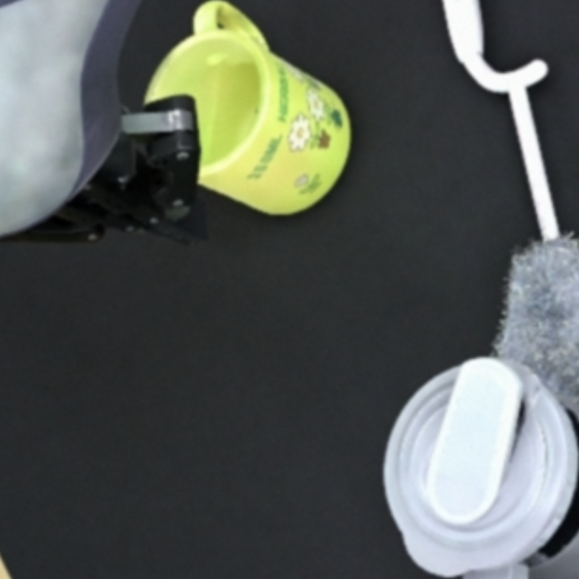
depth margin the yellow-green mug at (314, 134) over the spot at (21, 10) (m): 0.59
the spot at (375, 356) camera depth (m): 1.20
the spot at (508, 215) distance from lens (m): 1.17
